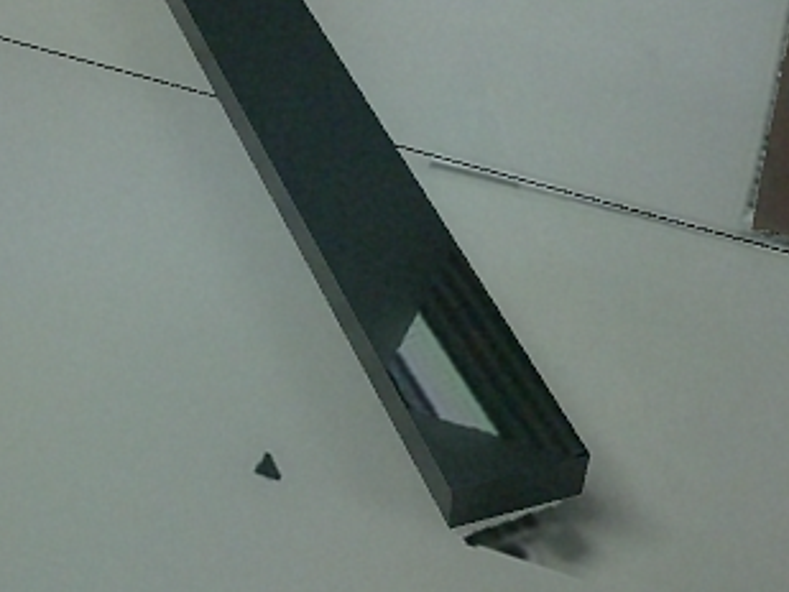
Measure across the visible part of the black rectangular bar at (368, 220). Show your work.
Real size ≈ 5.7 cm
Endpoints: (304, 255), (423, 191)
Apparent size = √((423 − 304)² + (255 − 191)²) = 135 px
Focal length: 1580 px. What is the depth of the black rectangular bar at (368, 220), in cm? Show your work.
Distance from the camera = focal length × real size ÷ apparent size = 1580 × 5.7 ÷ 135 = 66.7 cm
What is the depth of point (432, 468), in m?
0.575
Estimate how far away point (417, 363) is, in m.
0.589
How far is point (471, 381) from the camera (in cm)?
58.3
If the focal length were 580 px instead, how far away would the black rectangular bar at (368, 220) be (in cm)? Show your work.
Distance from the camera = focal length × real size ÷ apparent size = 580 × 5.7 ÷ 135 = 24.5 cm
